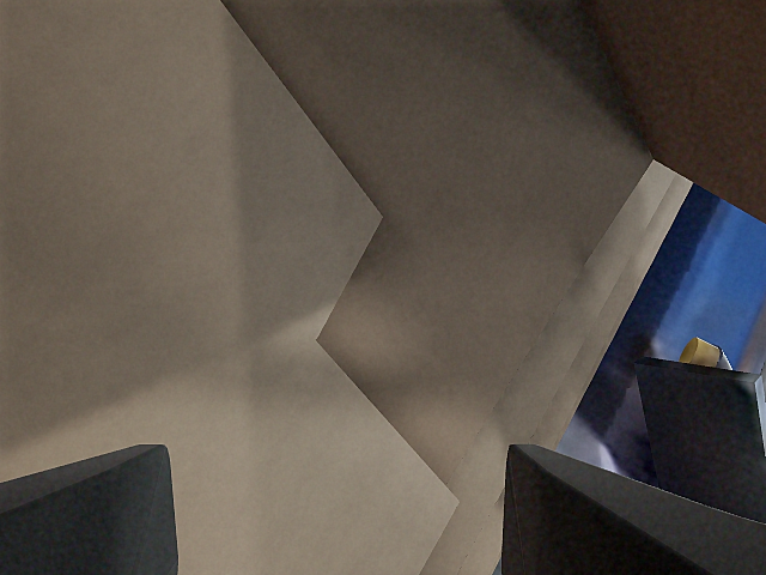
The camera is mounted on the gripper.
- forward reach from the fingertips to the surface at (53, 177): 99 millimeters.
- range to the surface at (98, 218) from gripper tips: 116 millimeters.
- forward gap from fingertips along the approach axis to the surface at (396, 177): 168 millimeters.
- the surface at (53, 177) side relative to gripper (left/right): Left.
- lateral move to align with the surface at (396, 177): Right: 8 millimeters.
